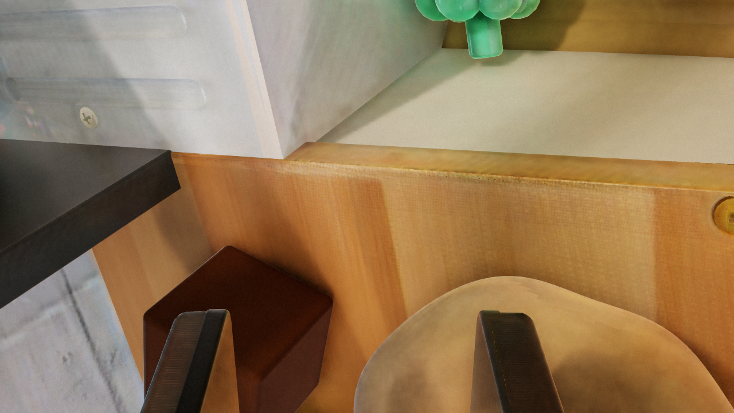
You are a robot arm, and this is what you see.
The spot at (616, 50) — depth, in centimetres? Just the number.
23.3
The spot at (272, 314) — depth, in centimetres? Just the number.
20.1
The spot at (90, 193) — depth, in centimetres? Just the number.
20.0
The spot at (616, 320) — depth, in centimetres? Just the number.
14.0
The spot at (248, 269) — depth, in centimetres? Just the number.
21.3
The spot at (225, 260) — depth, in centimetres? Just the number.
21.4
